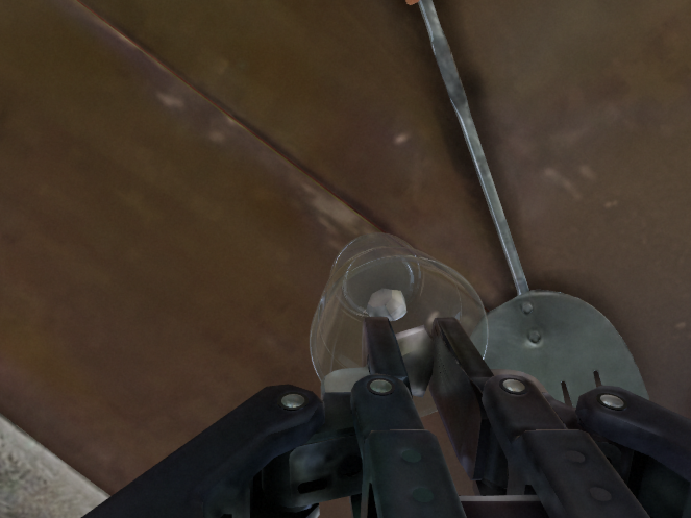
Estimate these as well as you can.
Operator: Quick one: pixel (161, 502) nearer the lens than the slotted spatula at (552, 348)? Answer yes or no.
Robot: Yes
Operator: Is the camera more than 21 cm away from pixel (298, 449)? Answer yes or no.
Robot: No
